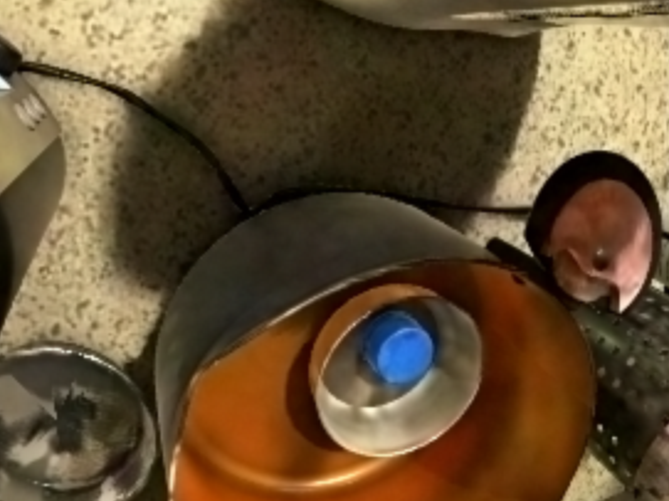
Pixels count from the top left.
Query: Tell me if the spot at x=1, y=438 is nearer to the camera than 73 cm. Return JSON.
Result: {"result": true}
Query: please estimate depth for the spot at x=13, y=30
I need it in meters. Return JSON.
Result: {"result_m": 0.305}
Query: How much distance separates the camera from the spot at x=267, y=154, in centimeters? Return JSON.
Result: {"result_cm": 37.2}
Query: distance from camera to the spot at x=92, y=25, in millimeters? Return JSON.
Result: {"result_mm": 319}
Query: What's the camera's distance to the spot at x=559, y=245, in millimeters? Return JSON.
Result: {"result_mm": 267}
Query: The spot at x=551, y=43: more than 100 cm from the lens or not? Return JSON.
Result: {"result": false}
